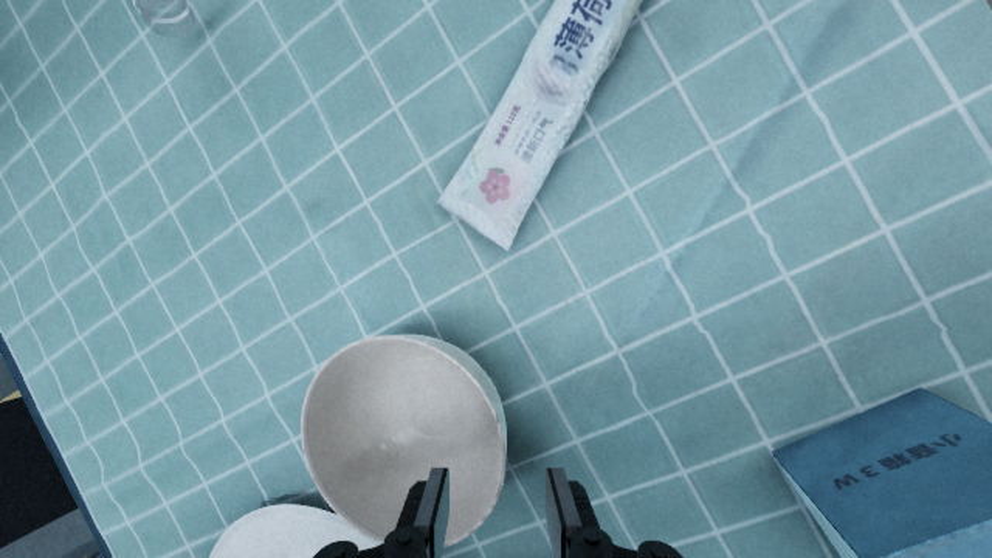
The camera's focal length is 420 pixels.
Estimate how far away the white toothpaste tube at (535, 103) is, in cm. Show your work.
Physical size: about 4.4 cm
Edges: (507, 88), (576, 126)
Size in the image = sqrt((576 - 507)^2 + (126 - 88)^2) = 79 px
Distance from the camera = focal length * physical size / size in the image = 420 * 4.4 / 79 = 23.4 cm
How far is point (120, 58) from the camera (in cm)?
31.2
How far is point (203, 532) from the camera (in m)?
0.338
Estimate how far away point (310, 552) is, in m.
0.304
